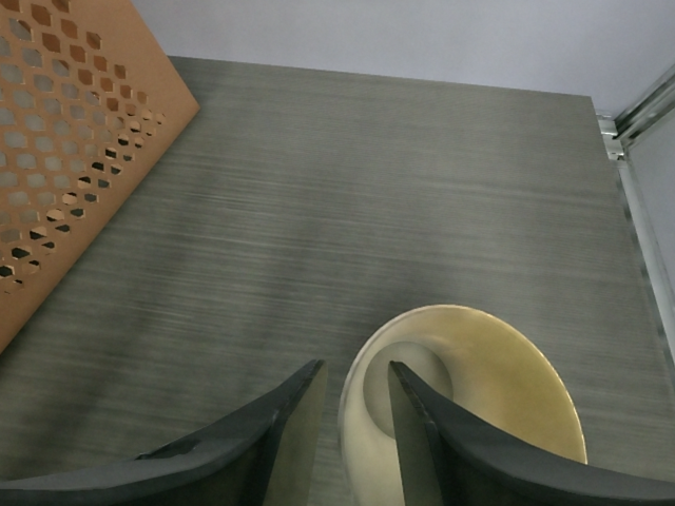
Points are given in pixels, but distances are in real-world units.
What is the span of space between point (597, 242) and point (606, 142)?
5.49 inches

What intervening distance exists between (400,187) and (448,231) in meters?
0.063

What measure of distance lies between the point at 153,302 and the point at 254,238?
9.1 cm

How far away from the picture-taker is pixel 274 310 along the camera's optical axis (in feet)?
0.678

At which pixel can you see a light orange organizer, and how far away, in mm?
[105,28], 207 mm

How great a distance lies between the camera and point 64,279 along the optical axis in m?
0.234

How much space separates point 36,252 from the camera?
0.214 meters

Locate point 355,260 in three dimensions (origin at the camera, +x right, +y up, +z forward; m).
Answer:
(0.018, -0.006, 0.215)

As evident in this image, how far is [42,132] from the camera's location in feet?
0.642

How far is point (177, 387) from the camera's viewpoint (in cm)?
19.3

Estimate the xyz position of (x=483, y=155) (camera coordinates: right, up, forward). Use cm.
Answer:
(15.1, 10.0, 24.4)

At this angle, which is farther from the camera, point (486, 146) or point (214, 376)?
point (486, 146)

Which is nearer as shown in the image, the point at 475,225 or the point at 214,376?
the point at 214,376

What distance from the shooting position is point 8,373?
0.209 metres

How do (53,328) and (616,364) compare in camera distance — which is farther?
(53,328)

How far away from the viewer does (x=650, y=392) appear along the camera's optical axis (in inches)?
6.18

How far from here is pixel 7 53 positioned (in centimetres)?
20.3

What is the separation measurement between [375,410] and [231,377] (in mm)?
105
